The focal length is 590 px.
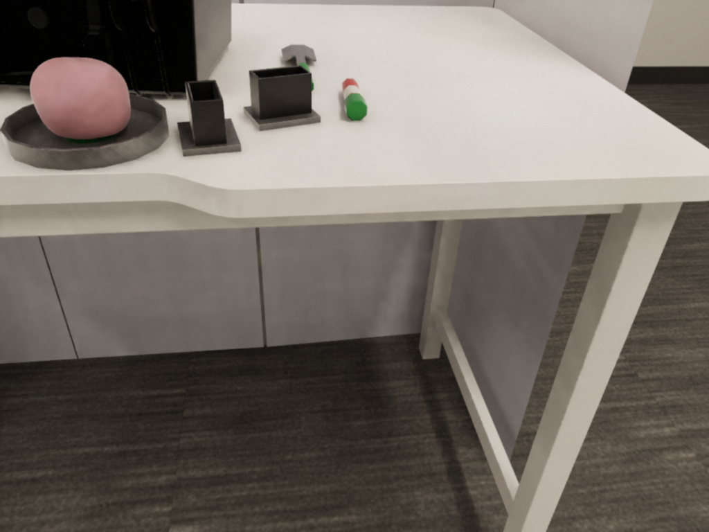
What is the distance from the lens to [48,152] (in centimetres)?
42.9

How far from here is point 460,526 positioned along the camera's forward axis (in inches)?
39.89

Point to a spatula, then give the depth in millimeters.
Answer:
(297, 48), 679 millimeters

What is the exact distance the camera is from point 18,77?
0.53m

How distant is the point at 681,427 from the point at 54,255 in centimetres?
131.0

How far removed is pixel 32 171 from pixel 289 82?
0.712 ft

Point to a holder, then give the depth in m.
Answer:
[199, 138], 0.464 m

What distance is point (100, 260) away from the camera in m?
1.16

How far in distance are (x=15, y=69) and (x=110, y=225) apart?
0.20 m

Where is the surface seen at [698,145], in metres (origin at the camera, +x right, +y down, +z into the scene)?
(0.310, -0.109, 0.529)

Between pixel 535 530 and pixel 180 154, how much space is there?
2.336 ft

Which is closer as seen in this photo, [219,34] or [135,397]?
[219,34]

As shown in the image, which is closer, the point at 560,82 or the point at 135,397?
the point at 560,82

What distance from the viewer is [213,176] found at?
1.445 feet

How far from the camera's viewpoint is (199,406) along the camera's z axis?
3.952ft

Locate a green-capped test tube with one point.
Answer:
(352, 95)

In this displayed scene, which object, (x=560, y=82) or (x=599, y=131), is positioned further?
(x=560, y=82)

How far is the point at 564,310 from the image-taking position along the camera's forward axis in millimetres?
1509

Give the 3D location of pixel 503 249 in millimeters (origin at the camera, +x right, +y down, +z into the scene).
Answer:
(262, -30, 1032)

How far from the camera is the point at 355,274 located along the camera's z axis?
127.9 cm
